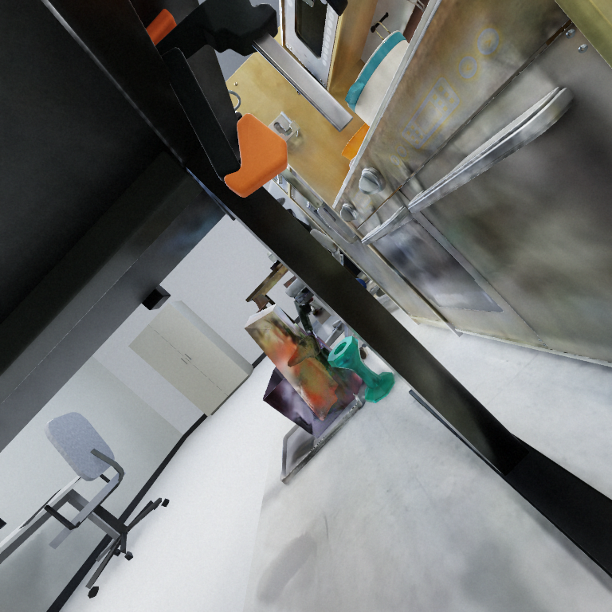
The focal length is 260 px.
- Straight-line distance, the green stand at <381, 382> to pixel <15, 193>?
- roughly 94.6 centimeters
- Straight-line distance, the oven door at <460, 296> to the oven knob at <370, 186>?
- roughly 34.9 centimeters
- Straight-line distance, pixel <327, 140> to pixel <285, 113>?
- roughly 14.3 centimeters
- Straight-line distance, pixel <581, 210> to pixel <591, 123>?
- roughly 9.4 centimeters
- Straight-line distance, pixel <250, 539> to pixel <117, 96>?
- roughly 117.3 centimeters
